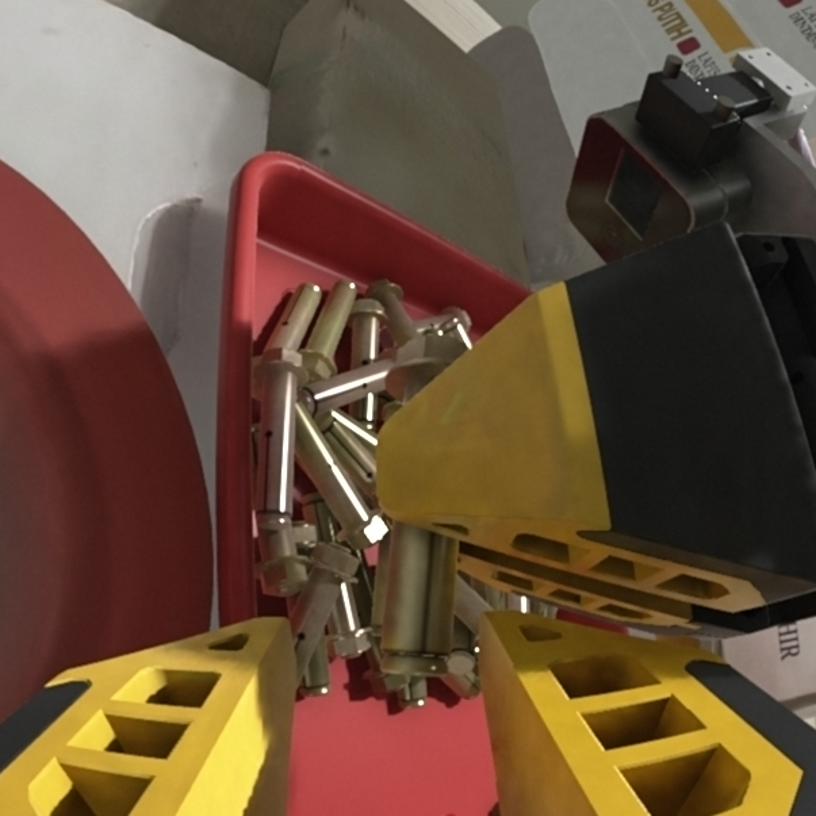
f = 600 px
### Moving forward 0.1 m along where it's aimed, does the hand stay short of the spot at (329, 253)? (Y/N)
Y

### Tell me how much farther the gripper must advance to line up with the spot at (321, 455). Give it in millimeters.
110 mm

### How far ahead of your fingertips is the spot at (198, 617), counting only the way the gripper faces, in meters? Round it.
0.05 m

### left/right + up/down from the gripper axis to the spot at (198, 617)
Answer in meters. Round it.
0.05 m left, 0.04 m down

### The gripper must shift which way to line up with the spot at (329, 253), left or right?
left

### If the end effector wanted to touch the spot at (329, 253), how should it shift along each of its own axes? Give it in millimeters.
21 mm left, 28 mm up, 201 mm forward

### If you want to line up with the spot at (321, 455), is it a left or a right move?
left

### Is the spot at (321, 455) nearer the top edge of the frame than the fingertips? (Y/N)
Y

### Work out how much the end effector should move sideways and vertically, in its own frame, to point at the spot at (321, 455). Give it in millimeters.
20 mm left, 25 mm down

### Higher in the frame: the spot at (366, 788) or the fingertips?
the fingertips

